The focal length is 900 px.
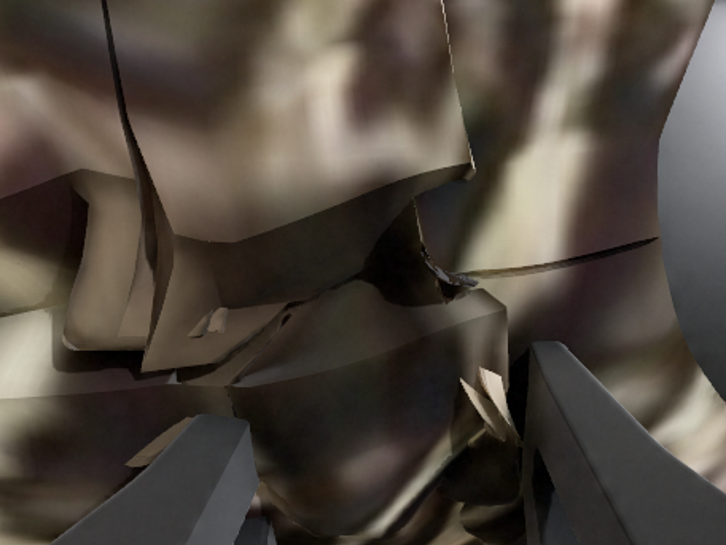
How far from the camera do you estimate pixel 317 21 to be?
3.59 inches

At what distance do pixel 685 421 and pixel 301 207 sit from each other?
6.0 cm

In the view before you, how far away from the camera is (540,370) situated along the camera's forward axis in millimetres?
97

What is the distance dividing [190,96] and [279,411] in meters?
0.033

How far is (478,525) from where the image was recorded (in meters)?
0.120

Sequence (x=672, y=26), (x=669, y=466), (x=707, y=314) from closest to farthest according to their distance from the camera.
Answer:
1. (x=669, y=466)
2. (x=672, y=26)
3. (x=707, y=314)

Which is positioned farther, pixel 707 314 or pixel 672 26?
pixel 707 314

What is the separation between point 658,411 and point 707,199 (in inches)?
4.99

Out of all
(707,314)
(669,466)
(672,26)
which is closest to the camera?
(669,466)

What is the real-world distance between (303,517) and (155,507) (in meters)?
0.027

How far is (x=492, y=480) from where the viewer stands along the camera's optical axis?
100mm

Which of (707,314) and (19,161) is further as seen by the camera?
(707,314)

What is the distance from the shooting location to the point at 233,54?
91 millimetres

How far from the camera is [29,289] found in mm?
111

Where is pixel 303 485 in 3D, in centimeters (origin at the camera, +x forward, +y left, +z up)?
(9.7, 0.6, -2.2)

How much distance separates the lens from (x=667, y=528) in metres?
0.066

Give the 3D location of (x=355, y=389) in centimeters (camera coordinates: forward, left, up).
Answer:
(9.3, 0.1, -1.2)

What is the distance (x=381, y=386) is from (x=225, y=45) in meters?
0.038

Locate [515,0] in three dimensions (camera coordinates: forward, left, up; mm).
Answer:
(95, -16, 29)

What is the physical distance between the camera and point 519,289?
102 mm

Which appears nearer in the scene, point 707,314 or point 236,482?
point 236,482

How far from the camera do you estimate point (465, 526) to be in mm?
123

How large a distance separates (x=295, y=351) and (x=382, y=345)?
0.012 m
